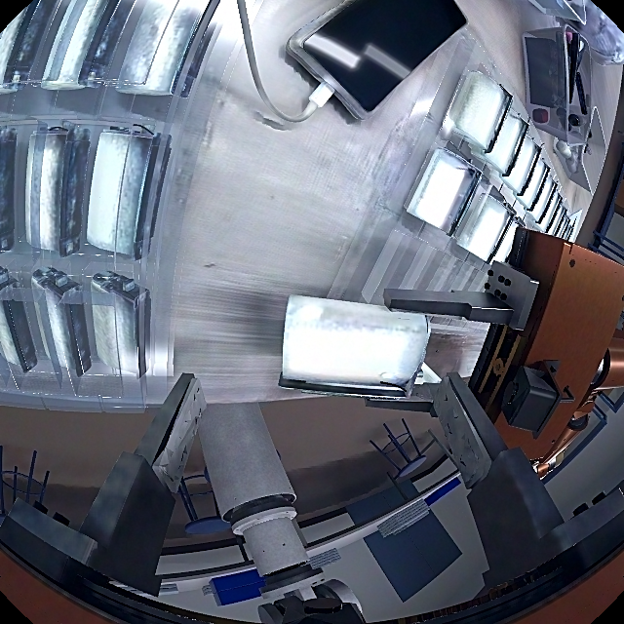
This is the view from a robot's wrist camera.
What depth does the camera see the white charging cable at (327,91) at (centimetres)?
Answer: 15.0 centimetres
Distance of the black phone at (394,31) from the lens (centimetres)?
Answer: 12.9 centimetres
How far from the camera would you say the clear box at (548,95) is (centimetres)?
Answer: 18.5 centimetres
From where the camera sits, does the point at (279,505) lie nearer than the white rounded block at (357,335)? Return a boolean.
Answer: false
Please compute the straight-line distance between the black phone at (394,31) and the clear box at (548,95). I need it in centimetres.
Answer: 23.2 centimetres
Could you estimate how far the point at (567,243) is from the camera (centimetres)?
Answer: 9.7 centimetres
